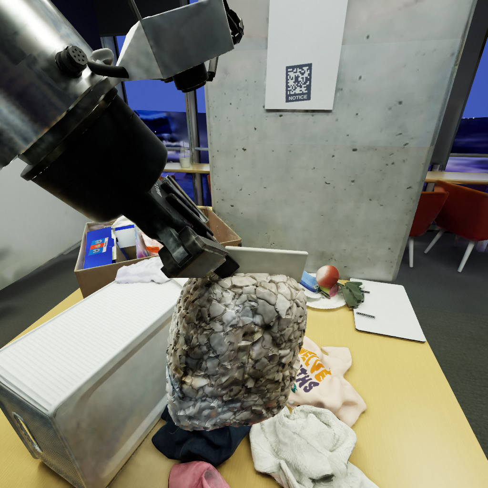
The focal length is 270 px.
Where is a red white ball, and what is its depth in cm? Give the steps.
Position in the image: (325, 273)
Endpoints: (320, 268), (361, 299)
Size in the image = sqrt((361 - 320)**2 + (299 - 268)**2) = 51 px
True size ~ 17.2 cm
Distance = focal length * true size / size in the image = 270 * 17.2 / 51 = 91.1 cm
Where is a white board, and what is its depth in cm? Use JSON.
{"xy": [384, 311], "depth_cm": 92.0}
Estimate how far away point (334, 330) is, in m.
0.86
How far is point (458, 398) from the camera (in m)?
1.41
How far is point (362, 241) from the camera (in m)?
1.03
